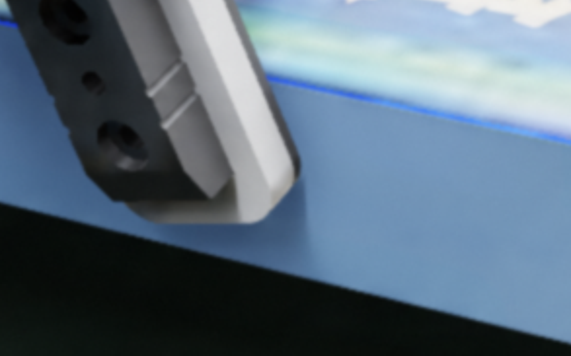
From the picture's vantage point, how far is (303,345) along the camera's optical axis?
0.351m

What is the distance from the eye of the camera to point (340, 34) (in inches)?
11.66

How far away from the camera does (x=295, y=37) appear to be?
29.7 centimetres

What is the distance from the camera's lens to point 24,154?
31.8 cm

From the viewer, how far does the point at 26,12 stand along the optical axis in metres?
0.283

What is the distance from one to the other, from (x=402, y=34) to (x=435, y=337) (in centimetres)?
6.5

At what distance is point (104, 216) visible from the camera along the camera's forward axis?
12.48 inches

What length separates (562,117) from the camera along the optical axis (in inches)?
10.93

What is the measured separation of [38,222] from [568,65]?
117 millimetres

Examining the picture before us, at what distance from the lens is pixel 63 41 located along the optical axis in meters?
0.283

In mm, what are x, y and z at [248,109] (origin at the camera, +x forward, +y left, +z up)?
(288, 4, 7)

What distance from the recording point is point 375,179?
0.956 ft

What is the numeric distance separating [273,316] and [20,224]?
45 millimetres

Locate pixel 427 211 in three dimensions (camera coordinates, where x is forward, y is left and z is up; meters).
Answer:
(0.290, -0.015, -0.004)

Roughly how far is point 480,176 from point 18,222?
11.5 cm

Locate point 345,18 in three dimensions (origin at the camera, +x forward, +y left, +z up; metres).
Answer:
(0.299, -0.007, 0.018)
